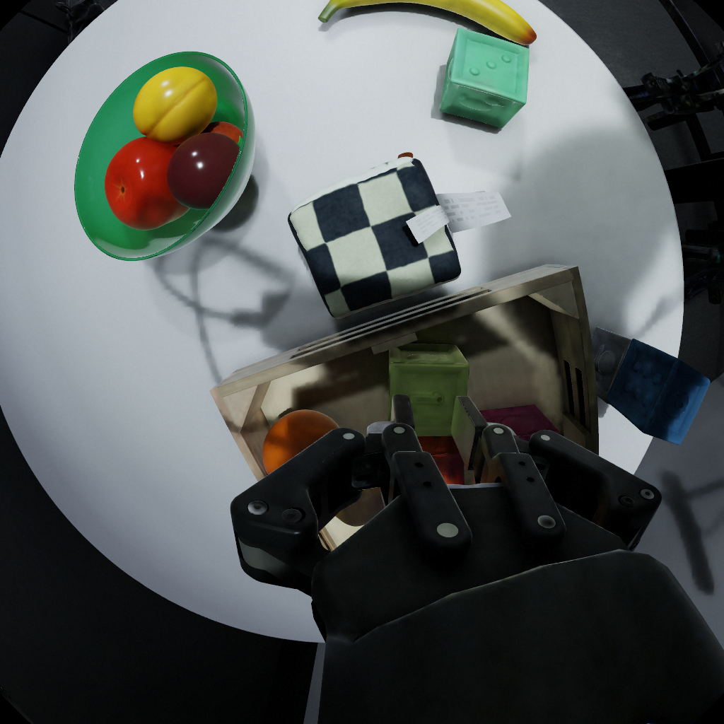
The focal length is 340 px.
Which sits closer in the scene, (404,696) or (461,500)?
(404,696)

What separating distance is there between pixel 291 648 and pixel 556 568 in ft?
4.414

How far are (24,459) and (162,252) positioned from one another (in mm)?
724

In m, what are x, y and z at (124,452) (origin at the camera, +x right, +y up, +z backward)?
(-0.291, -0.110, -0.333)

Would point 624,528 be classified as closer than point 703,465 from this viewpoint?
Yes

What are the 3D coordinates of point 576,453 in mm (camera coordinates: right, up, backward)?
(78, -33, -103)

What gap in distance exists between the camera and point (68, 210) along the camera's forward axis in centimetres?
25.0

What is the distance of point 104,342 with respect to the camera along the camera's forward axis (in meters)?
0.292

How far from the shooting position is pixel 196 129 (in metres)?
0.174

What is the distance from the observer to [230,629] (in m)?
0.765

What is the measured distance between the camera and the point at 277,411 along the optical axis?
0.958ft

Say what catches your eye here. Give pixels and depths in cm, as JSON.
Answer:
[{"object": "blue cube", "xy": [641, 397], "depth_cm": 17.9}, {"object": "green cube", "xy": [483, 79], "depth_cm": 16.0}, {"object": "yellow fruit", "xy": [159, 104], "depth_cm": 14.2}]

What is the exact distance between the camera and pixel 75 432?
336mm

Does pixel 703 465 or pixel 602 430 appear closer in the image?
pixel 602 430

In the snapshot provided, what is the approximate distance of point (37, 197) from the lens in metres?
0.245

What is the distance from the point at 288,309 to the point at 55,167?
1.176ft

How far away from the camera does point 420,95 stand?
0.209 m

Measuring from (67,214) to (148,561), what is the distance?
20.14 inches
